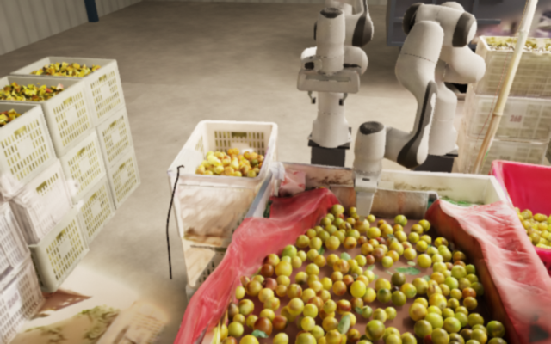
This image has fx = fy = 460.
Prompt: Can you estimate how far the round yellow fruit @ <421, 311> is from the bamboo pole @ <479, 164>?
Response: 0.74 m

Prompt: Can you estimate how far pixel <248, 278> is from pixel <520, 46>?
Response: 1.09 m

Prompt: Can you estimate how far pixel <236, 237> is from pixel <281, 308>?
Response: 0.22 m

